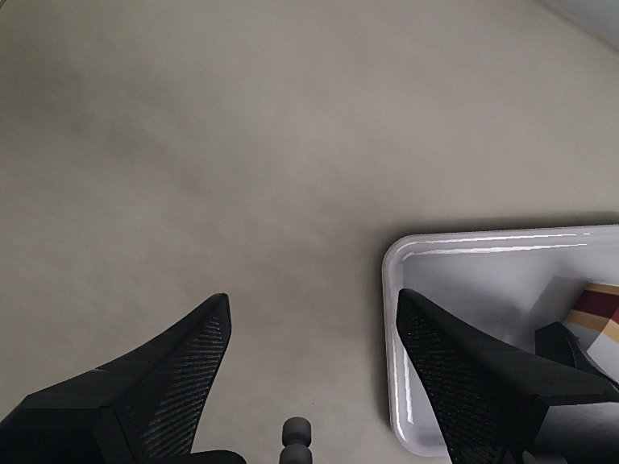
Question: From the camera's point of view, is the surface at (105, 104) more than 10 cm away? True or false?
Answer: true

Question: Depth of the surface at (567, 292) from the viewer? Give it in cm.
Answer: about 23.0 cm

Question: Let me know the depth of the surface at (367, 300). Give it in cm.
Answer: about 23.6 cm

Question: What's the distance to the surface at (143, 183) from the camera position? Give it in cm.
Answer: about 24.1 cm

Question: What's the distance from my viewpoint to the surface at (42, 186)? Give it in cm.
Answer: about 24.2 cm

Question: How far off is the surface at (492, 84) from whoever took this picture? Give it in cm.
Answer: about 24.0 cm

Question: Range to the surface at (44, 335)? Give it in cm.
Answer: about 23.8 cm

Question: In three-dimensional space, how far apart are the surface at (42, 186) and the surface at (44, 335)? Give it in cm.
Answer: about 14.3 cm

